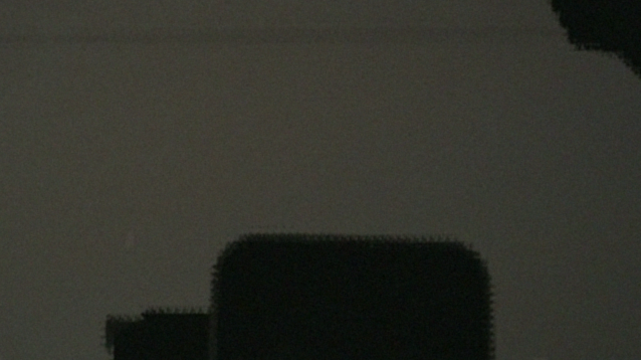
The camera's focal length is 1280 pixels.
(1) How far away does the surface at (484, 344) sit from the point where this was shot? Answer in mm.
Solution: Estimated at 95 mm.
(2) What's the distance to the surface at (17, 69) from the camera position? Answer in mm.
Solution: Roughly 97 mm from the viewpoint.
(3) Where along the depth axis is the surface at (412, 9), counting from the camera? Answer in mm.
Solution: Roughly 99 mm from the viewpoint.
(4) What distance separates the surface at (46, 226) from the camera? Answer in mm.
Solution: It's roughly 96 mm from the lens.
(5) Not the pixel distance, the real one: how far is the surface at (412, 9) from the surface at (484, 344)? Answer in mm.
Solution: Somewhere around 26 mm.
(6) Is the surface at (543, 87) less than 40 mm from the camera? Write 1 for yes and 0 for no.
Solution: 0
